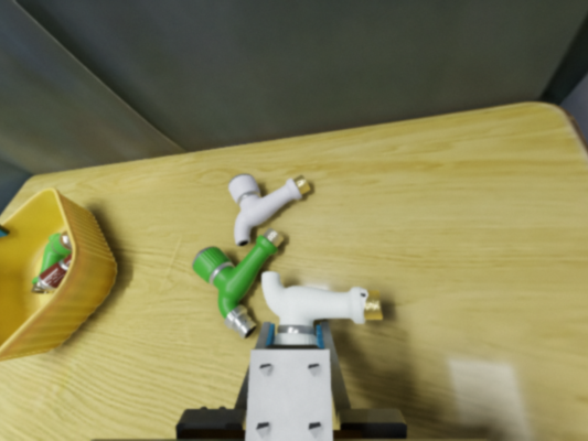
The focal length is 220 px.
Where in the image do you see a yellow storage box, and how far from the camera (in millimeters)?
(30,324), 244 millimeters

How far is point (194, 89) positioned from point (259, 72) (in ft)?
0.298

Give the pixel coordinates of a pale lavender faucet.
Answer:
(257,215)

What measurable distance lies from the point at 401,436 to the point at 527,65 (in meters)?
0.321

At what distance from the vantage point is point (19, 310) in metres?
0.332

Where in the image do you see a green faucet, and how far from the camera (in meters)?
[242, 277], 0.226 meters

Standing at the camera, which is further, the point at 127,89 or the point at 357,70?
the point at 127,89

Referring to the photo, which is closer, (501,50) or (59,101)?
(501,50)

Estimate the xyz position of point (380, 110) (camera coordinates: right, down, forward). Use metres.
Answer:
(0.108, -0.135, 0.273)

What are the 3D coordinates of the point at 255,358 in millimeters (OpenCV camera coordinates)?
(-13, 47, 76)

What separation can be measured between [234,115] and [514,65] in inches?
12.30

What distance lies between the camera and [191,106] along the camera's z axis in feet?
1.011

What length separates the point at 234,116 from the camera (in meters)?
0.314

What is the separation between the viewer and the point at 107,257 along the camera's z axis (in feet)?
1.052

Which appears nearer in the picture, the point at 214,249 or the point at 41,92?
the point at 214,249

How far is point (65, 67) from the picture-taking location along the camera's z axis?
280 mm

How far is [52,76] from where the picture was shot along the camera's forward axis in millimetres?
297

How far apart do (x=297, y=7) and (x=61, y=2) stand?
8.81 inches

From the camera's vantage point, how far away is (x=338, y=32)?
21.0 cm

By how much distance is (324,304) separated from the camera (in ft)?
0.554
